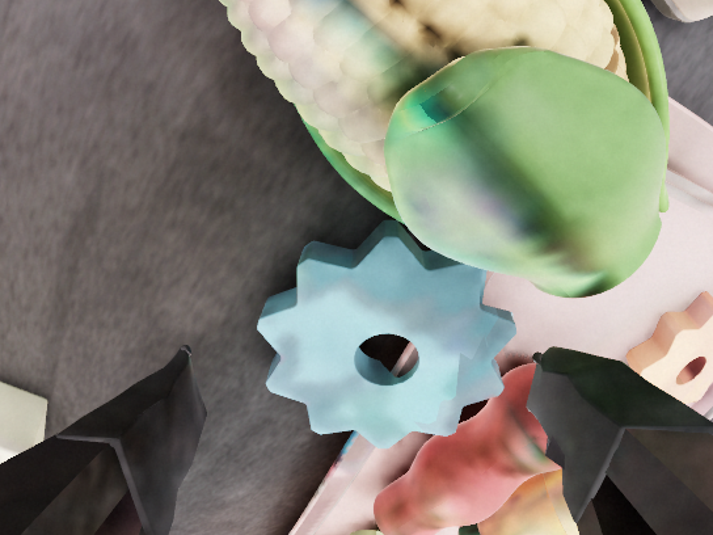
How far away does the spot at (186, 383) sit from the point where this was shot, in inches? ~2.8 inches
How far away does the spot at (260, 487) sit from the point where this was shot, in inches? ~5.5 inches
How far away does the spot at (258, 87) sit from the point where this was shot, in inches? ~2.9 inches
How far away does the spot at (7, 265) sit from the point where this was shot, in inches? ~3.2 inches
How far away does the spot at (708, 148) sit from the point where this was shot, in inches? ~3.0 inches
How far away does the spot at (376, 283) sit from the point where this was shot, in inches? ~3.3 inches
